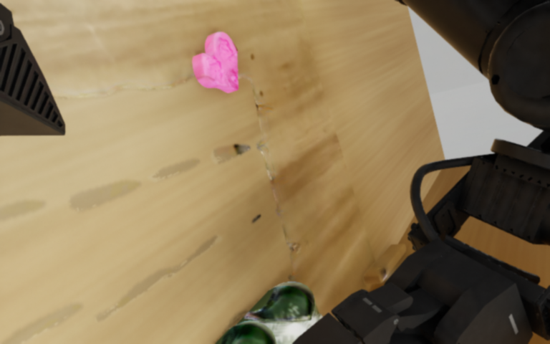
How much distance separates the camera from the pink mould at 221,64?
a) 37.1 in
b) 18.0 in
b
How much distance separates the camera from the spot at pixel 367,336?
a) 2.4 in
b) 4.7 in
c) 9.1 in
c
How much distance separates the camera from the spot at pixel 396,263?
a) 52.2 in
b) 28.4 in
b
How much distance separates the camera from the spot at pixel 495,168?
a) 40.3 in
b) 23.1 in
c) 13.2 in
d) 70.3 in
c
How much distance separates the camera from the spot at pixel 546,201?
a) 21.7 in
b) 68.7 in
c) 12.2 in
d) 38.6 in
c
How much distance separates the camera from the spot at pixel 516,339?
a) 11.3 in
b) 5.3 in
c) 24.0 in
a
